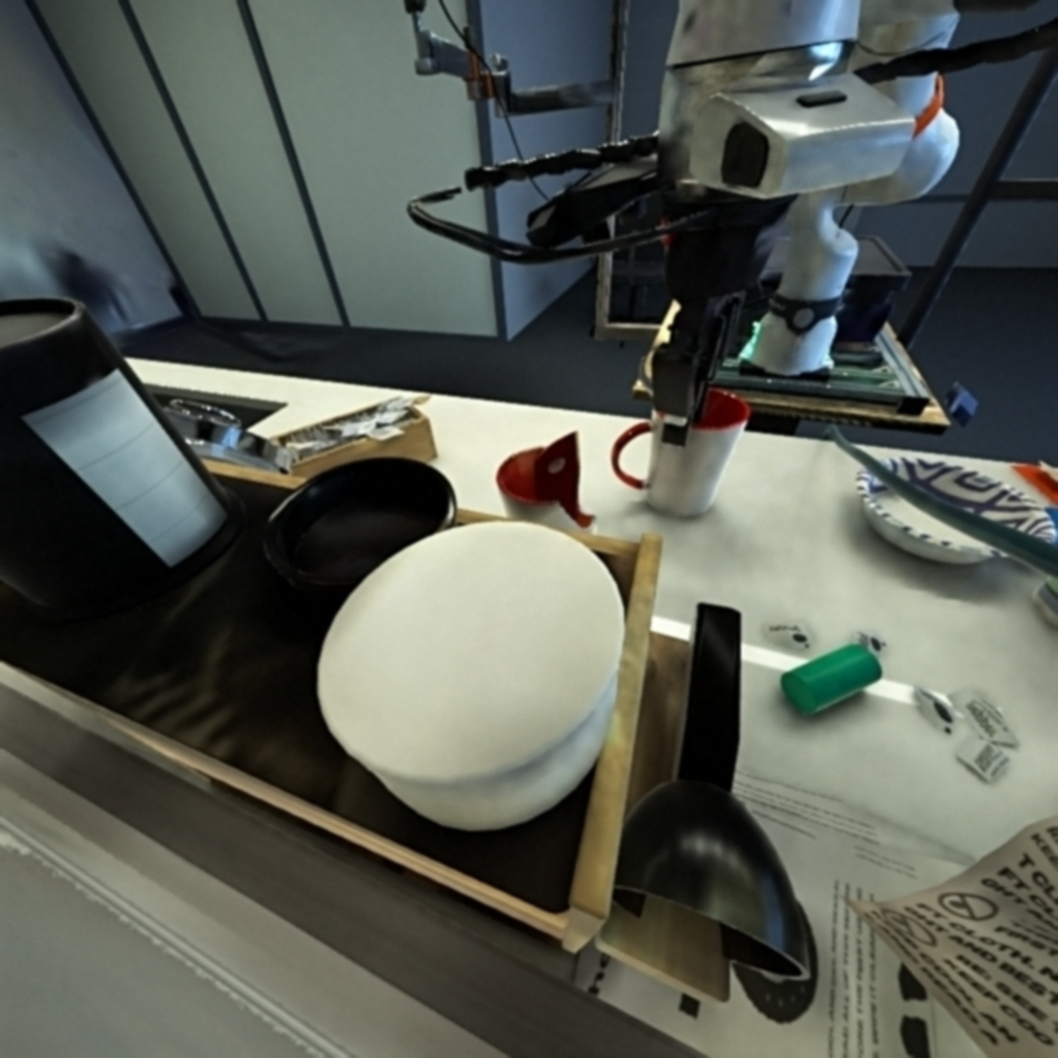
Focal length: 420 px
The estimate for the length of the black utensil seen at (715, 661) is 6cm.
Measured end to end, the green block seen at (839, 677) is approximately 7cm.
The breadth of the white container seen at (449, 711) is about 7cm.
